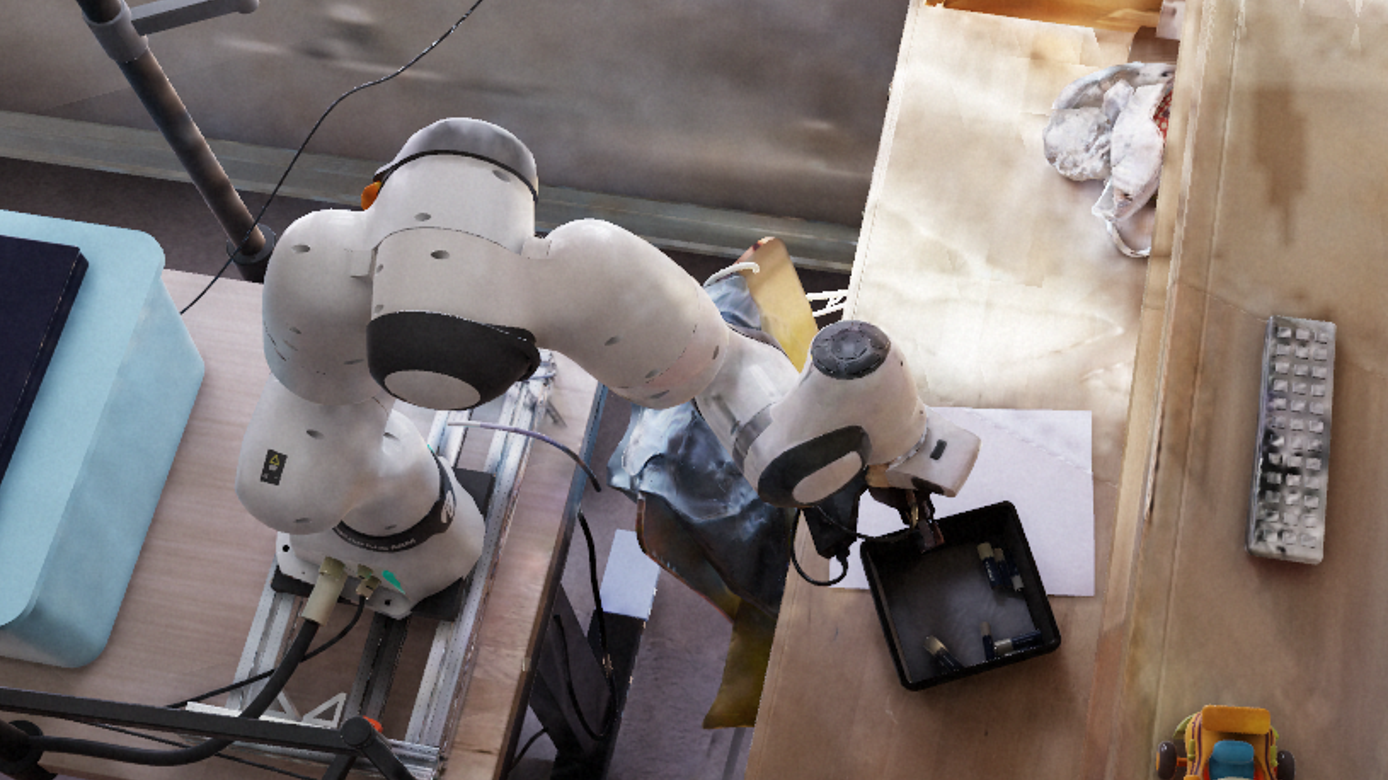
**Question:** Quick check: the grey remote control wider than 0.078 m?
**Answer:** no

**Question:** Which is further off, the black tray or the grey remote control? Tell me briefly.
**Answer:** the black tray

